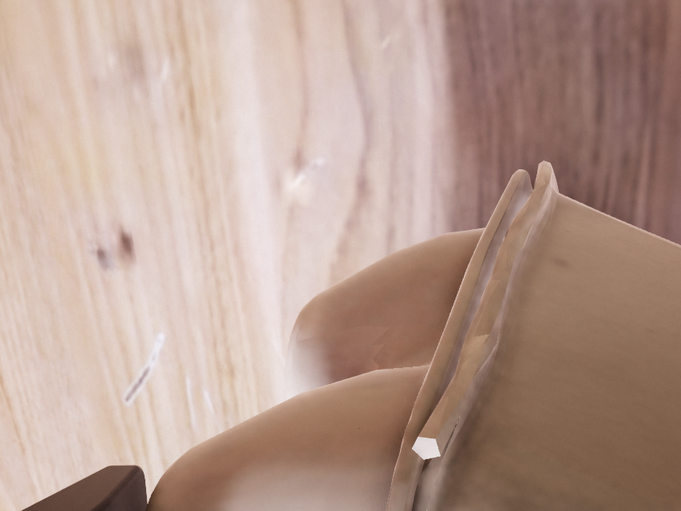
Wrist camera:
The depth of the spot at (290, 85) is 0.24 m.
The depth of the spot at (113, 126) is 0.28 m.
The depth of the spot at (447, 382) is 0.08 m.
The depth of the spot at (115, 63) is 0.27 m.
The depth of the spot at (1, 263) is 0.33 m.
